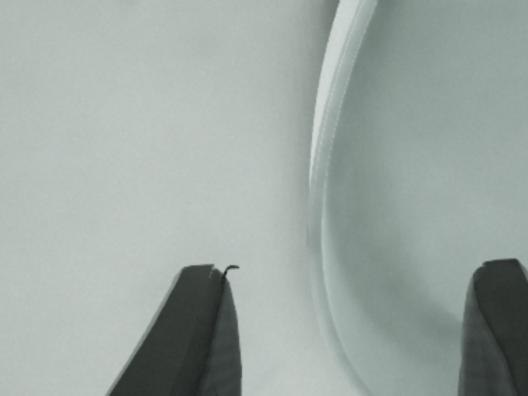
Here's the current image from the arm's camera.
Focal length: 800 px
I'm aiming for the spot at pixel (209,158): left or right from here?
The answer is left.
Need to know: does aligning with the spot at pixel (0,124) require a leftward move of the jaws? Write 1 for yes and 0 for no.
1
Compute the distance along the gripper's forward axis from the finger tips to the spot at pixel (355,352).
Something like 2.9 centimetres.
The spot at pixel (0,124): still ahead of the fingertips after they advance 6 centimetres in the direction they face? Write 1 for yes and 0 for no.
0
